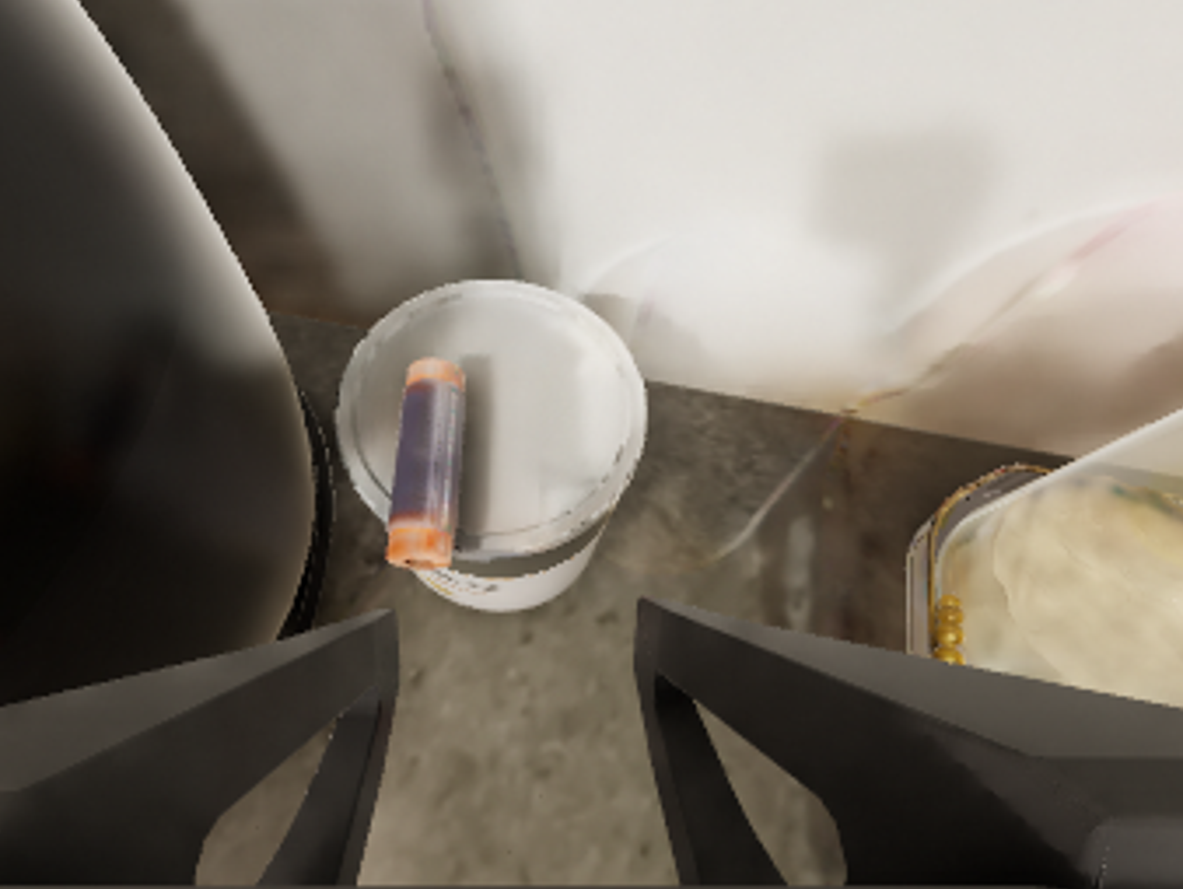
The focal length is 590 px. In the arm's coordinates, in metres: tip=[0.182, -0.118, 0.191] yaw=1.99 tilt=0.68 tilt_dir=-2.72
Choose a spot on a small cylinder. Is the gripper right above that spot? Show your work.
Small cylinder: at (411, 502)
Going straight down, the gripper lands at: (517, 691)
Gap right in the picture ≈ -0.027 m
Gap up in the picture ≈ 0.038 m
Picture right, in the arm's axes = (cos(yaw), sin(yaw)) = (cos(1.99), sin(1.99)) = (-0.407, 0.913)
Picture up, in the arm's axes = (-sin(yaw), cos(yaw)) = (-0.913, -0.407)
Move = gap right * picture right + gap up * picture up = -0.027 * (-0.407, 0.913) + 0.038 * (-0.913, -0.407) = (-0.024, -0.040) m
Goal = tip + move = (0.182, -0.118) + (-0.024, -0.040) = (0.158, -0.158) m
Length of the move = sqrt((-0.024)^2 + (-0.040)^2) = 0.047 m
Lined up (within 0.02 m)? 0.047 >= 0.02, so no
